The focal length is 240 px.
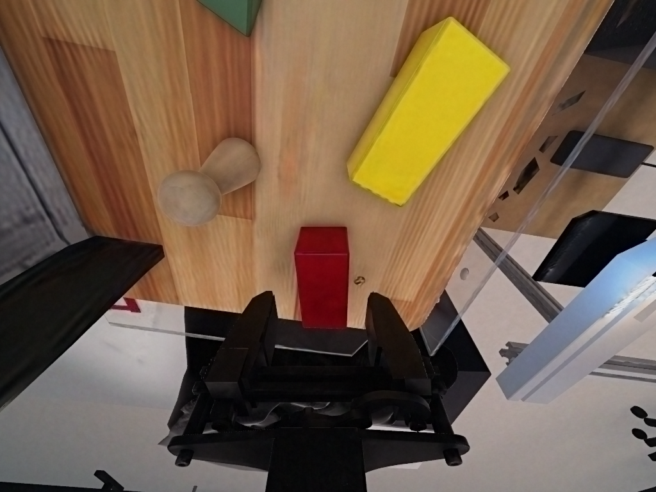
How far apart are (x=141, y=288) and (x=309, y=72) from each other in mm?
191

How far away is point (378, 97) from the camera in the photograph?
0.112 m

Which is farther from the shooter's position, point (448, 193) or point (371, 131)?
point (448, 193)

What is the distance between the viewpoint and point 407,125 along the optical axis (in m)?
0.092

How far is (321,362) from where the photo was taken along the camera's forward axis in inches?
11.89

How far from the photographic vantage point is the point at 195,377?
1.043ft

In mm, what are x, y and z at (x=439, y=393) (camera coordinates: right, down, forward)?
(44, 58, 95)

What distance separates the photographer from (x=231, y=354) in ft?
0.314

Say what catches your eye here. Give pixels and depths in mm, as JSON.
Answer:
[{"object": "yellow rectangular block", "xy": [437, 68], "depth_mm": 82}]

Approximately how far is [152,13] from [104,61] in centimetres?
3.2

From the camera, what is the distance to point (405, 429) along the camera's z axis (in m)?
0.434

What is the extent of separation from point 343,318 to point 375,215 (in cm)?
6.7

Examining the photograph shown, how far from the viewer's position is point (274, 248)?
0.160 meters

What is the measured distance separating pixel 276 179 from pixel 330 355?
253 millimetres

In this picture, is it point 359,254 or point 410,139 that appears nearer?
point 410,139

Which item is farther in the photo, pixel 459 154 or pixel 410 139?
pixel 459 154

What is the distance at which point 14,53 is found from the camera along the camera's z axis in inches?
4.15

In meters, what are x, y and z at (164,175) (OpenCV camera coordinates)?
(-0.092, -0.040, 0.134)
